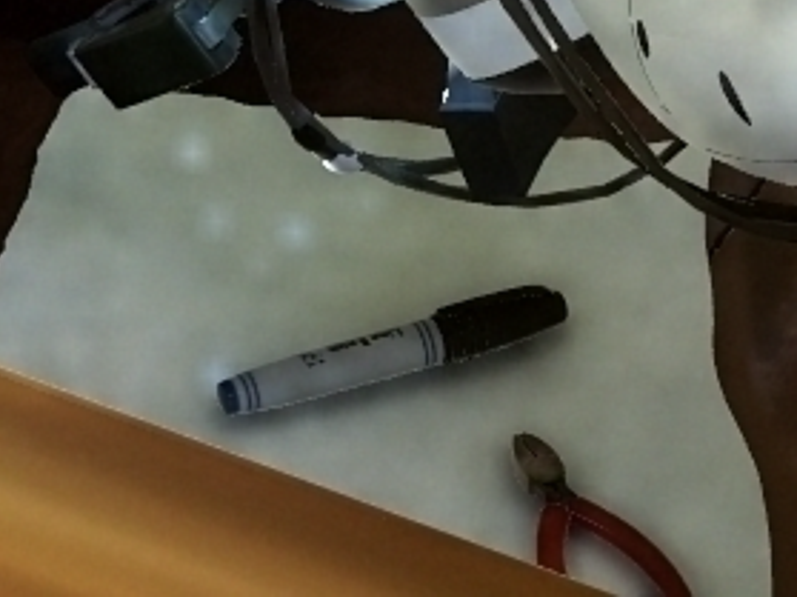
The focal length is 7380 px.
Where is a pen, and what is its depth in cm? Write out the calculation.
Pixel: (275, 384)
Endpoints: (217, 400), (442, 338)
Size in the image = √((442 − 217)² + (400 − 338)²) = 233 px
Physical size ≈ 8.8 cm
Depth = focal length × physical size ÷ size in the image = 7380 × 8.8 ÷ 233 = 278.7 cm
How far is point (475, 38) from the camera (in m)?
2.352
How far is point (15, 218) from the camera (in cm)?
279.3
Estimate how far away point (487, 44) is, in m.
2.350
